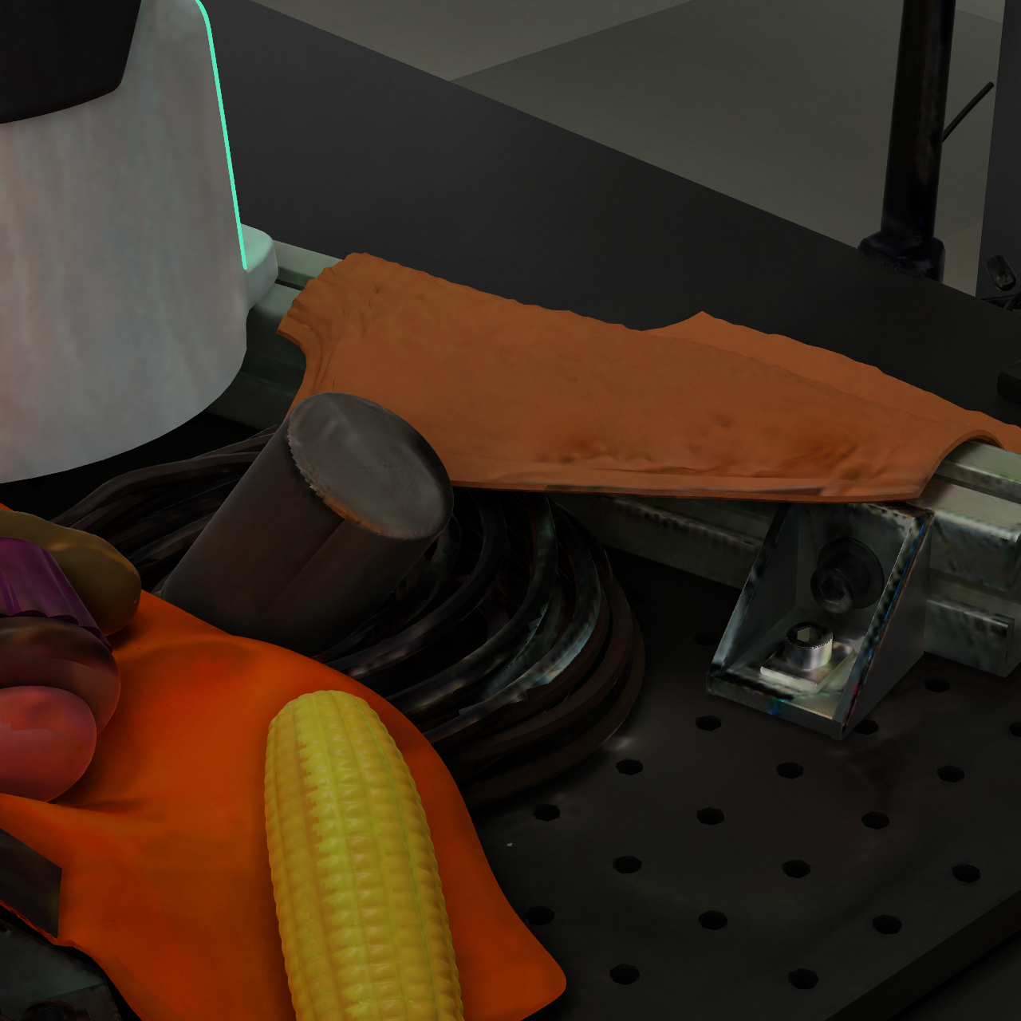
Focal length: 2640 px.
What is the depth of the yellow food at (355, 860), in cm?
49.9
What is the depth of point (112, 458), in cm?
72.2
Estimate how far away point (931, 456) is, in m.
0.620
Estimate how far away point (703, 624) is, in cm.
64.5
